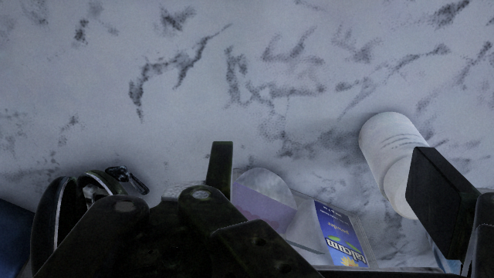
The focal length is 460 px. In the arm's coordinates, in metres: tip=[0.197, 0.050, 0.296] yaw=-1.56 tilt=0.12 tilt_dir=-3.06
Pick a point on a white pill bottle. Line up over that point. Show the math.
White pill bottle: pixel (383, 136)
Where the gripper would land: (274, 15)
Error right in the picture: about 0.094 m
Error up in the picture: about -0.089 m
Picture right, in the arm's axes = (cos(yaw), sin(yaw)) = (cos(-1.56), sin(-1.56)) = (0.011, -1.000)
Picture up, in the arm's axes = (-sin(yaw), cos(yaw)) = (1.000, 0.011)
Move = error right * picture right + error up * picture up = 0.094 * (0.011, -1.000) + (-0.089) * (1.000, 0.011) = (-0.088, -0.095) m
Target = tip + move = (0.197, 0.050) + (-0.088, -0.095) = (0.109, -0.045) m
Length of the move = sqrt((-0.088)^2 + (-0.095)^2) = 0.129 m
Lined up to begin with (within 0.02 m)? 0.129 >= 0.02, so no
